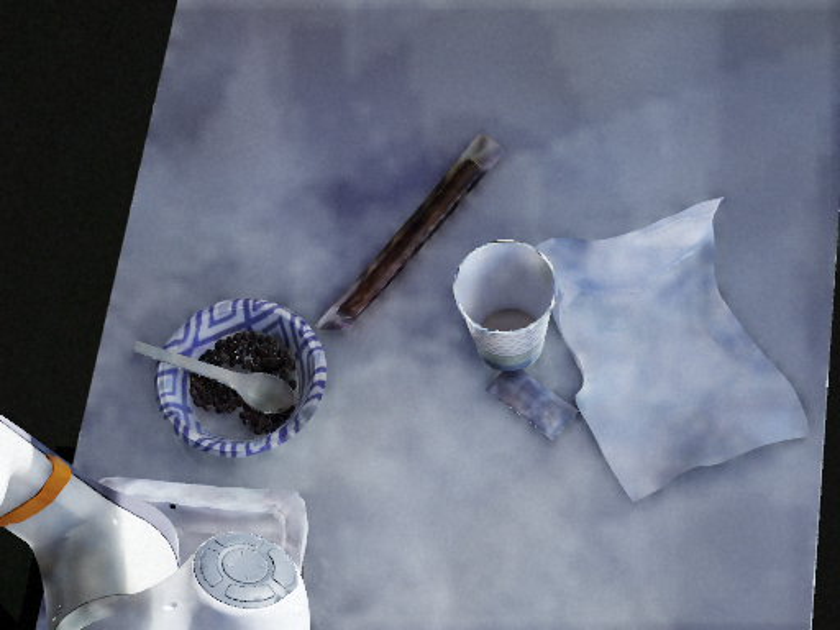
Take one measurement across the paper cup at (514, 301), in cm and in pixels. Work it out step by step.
Actual size ≈ 8.4 cm
Opposite edges: (467, 323), (557, 281)
Size in the image = √((557 − 467)² + (323 − 281)²) = 99 px
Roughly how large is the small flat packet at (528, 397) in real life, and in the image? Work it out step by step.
Actual size ≈ 7.5 cm
Opposite edges: (498, 375), (565, 425)
Size in the image = √((565 − 498)² + (425 − 375)²) = 84 px
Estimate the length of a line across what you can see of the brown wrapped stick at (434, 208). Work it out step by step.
Actual size ≈ 24.0 cm
Opposite edges: (329, 329), (493, 141)
Size in the image = √((493 − 329)² + (329 − 141)²) = 249 px
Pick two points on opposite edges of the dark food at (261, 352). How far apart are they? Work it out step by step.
Actual size ≈ 7.1 cm
Opposite edges: (214, 345), (291, 358)
Size in the image = √((291 − 214)² + (358 − 345)²) = 78 px
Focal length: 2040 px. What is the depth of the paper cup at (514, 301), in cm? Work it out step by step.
Depth = focal length × actual size ÷ size in the image = 2040 × 8.4 ÷ 99 = 173.1 cm
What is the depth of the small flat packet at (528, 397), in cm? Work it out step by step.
Depth = focal length × actual size ÷ size in the image = 2040 × 7.5 ÷ 84 = 182.1 cm
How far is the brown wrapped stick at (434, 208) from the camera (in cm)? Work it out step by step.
Depth = focal length × actual size ÷ size in the image = 2040 × 24.0 ÷ 249 = 196.6 cm
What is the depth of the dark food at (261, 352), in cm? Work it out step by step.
Depth = focal length × actual size ÷ size in the image = 2040 × 7.1 ÷ 78 = 185.7 cm
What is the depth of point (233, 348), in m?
1.83
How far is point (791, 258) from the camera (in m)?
1.83
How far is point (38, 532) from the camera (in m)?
1.42
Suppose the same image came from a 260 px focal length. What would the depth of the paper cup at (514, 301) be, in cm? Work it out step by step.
Depth = focal length × actual size ÷ size in the image = 260 × 8.4 ÷ 99 = 22.1 cm
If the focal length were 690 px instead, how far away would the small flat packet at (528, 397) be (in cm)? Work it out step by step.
Depth = focal length × actual size ÷ size in the image = 690 × 7.5 ÷ 84 = 61.6 cm
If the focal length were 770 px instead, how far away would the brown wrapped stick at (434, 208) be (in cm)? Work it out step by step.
Depth = focal length × actual size ÷ size in the image = 770 × 24.0 ÷ 249 = 74.2 cm
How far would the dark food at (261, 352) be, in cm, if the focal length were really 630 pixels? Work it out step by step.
Depth = focal length × actual size ÷ size in the image = 630 × 7.1 ÷ 78 = 57.3 cm
